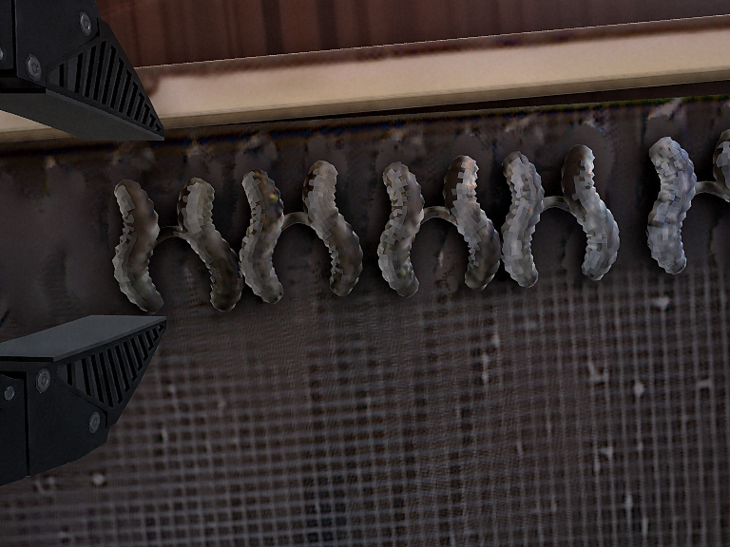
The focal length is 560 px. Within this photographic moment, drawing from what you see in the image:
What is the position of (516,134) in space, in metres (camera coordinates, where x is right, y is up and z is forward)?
(0.063, 0.057, 0.231)

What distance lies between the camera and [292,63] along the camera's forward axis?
210 mm

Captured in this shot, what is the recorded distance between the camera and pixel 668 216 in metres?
0.22

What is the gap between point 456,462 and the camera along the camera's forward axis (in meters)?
0.24

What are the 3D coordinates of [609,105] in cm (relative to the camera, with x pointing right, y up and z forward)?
(10.1, 6.9, 23.0)

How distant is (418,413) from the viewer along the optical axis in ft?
0.79

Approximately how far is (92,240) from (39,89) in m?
0.12

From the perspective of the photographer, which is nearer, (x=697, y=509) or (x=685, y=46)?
(x=685, y=46)

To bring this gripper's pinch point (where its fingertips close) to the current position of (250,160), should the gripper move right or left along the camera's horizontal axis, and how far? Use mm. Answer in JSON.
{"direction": "right", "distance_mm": 35}

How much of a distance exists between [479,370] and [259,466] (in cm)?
10.3

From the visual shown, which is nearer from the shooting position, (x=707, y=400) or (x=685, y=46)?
(x=685, y=46)

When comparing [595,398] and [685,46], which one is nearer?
[685,46]

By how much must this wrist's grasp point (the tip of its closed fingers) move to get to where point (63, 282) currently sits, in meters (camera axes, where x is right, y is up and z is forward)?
(-0.045, -0.020, 0.037)

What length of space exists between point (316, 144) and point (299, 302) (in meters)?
0.07

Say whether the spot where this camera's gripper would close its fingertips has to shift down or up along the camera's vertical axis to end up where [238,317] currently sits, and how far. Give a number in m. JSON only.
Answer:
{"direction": "down", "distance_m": 0.035}

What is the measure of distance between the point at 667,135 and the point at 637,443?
0.427ft

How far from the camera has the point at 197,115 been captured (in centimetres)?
21.5

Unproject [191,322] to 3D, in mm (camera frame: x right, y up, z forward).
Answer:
(-74, -21, 238)

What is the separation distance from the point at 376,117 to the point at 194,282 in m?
0.10

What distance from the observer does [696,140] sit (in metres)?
0.23

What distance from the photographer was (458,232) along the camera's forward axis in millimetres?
234

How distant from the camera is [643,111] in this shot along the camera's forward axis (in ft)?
0.76

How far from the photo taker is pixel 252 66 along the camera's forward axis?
0.689 ft

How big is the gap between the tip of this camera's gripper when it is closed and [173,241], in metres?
0.04

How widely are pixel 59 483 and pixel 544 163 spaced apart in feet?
0.81
